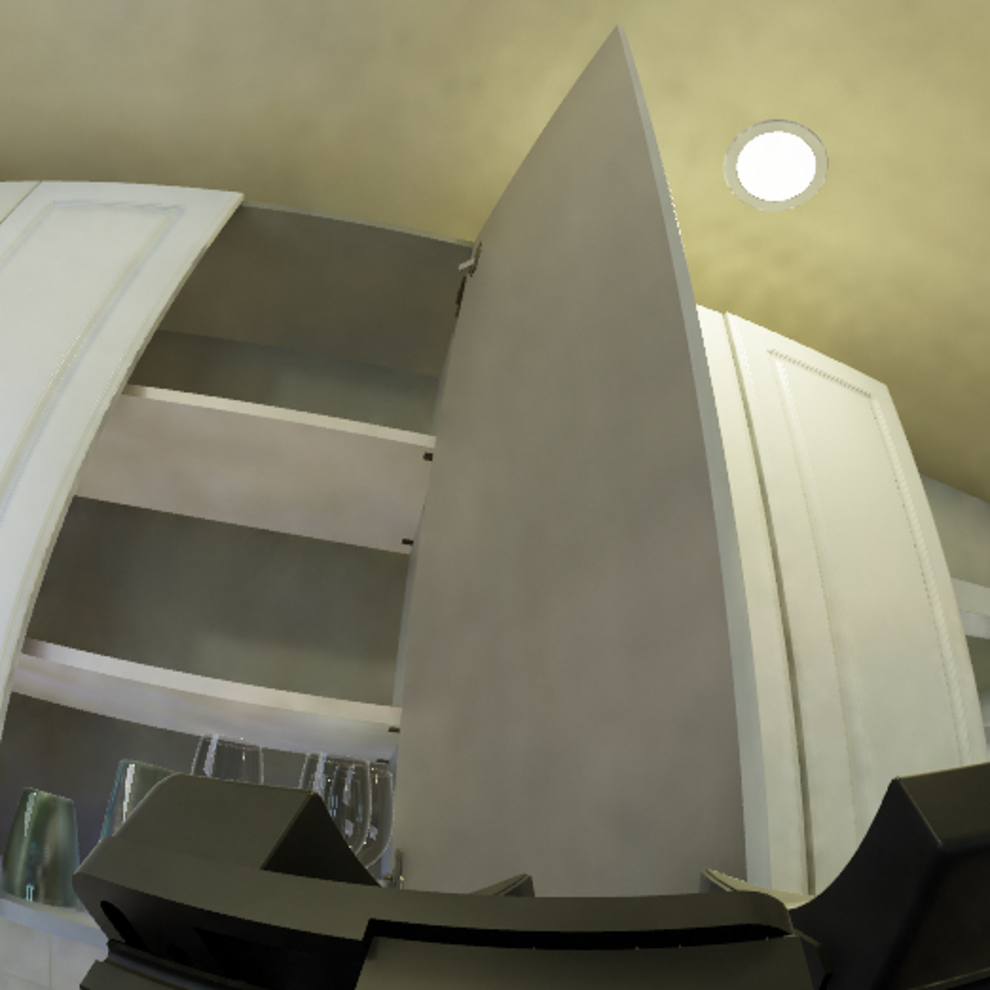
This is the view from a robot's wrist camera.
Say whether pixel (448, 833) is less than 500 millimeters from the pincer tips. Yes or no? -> Yes
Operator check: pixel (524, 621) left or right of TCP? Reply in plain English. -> Measured against the claw, pixel (524, 621) lies left.
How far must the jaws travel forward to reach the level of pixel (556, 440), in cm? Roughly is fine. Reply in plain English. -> For the fingertips to be even with pixel (556, 440), the arm must advance 23 centimeters.
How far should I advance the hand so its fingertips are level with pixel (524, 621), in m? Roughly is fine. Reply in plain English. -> Ignoring sideways offset, pixel (524, 621) is ahead of the fingertips along the approach axis by 0.18 meters.
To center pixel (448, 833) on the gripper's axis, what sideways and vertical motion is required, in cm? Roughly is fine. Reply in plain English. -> The alignment correction needed for pixel (448, 833) in the end effector's frame is 9 centimeters to the left and 14 centimeters down.
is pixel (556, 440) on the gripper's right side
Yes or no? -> No
